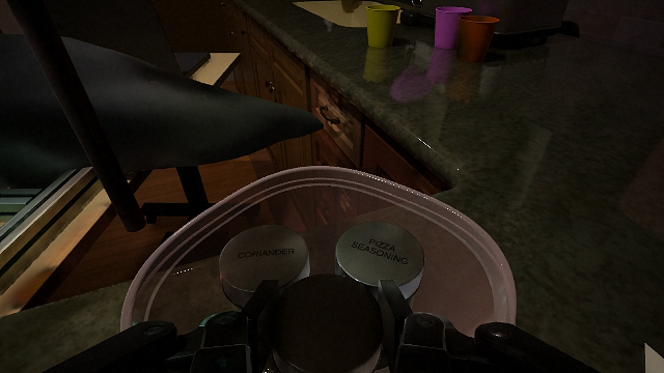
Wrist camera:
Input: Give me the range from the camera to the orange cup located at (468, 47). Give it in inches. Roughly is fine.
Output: 28
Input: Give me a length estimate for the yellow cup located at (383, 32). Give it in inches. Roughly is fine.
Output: 4
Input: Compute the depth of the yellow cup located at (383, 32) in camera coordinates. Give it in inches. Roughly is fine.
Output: 32
